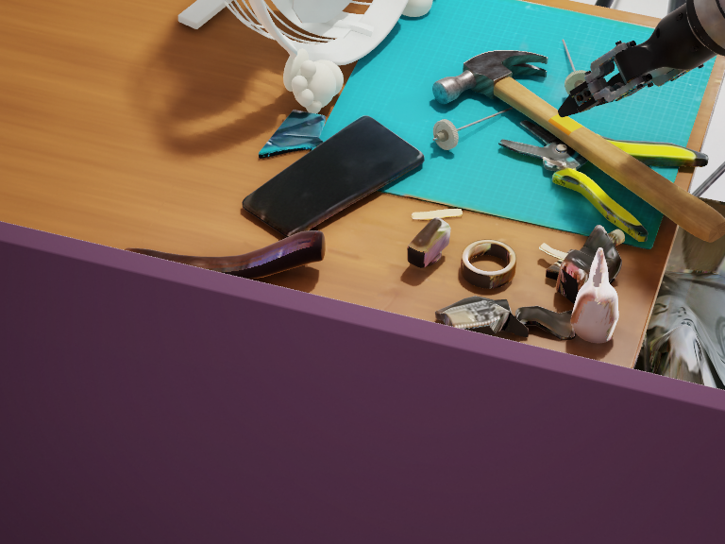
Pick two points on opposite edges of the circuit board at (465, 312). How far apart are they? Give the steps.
True span ≈ 6.4 cm
Edges: (438, 309), (517, 319)
Apparent span = √((517 - 438)² + (319 - 309)²) = 80 px
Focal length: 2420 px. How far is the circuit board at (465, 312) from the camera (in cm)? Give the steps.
Depth = focal length · true span / apparent span = 2420 · 6.4 / 80 = 193.6 cm
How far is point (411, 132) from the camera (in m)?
2.10
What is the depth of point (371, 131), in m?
2.08
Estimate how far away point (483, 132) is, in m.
2.10
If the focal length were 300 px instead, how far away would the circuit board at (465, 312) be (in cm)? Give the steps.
Depth = focal length · true span / apparent span = 300 · 6.4 / 80 = 24.0 cm
